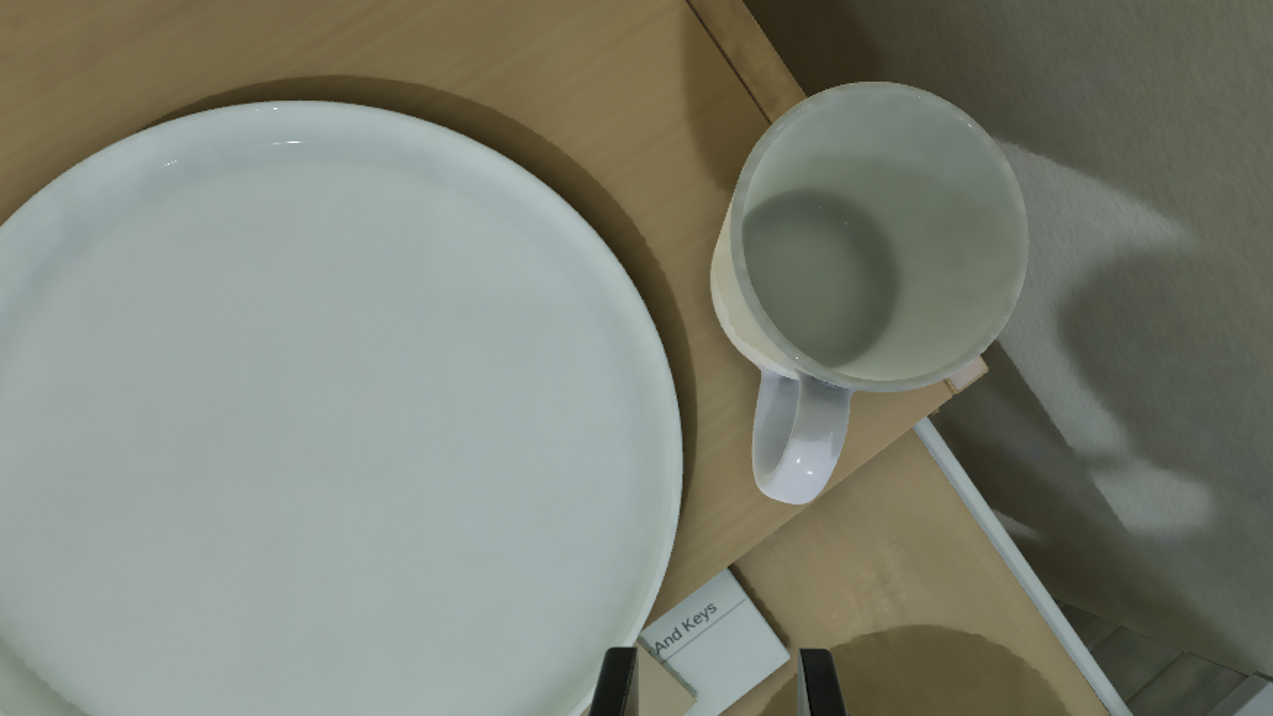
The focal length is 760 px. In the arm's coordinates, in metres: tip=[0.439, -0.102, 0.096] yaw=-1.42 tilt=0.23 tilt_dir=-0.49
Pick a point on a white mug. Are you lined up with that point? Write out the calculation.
White mug: at (881, 248)
Spot straight below the gripper: (664, 552)
Offset right in the picture ≈ 0.089 m
Offset up in the picture ≈ 0.125 m
Picture right, in the arm's axes = (cos(yaw), sin(yaw)) = (cos(-1.42), sin(-1.42)) = (0.150, -0.989)
Picture up, in the arm's axes = (-sin(yaw), cos(yaw)) = (0.989, 0.150)
Move = offset right × picture right + offset up × picture up = 0.089 × (0.150, -0.989) + 0.125 × (0.989, 0.150) = (0.137, -0.069) m
Goal = tip + move = (0.439, -0.102) + (0.137, -0.069) = (0.576, -0.171) m
Distance to move = √(0.137² + (-0.069)²) = 0.153 m
Lined up (within 0.02 m)? 0.153 ≥ 0.02, so no
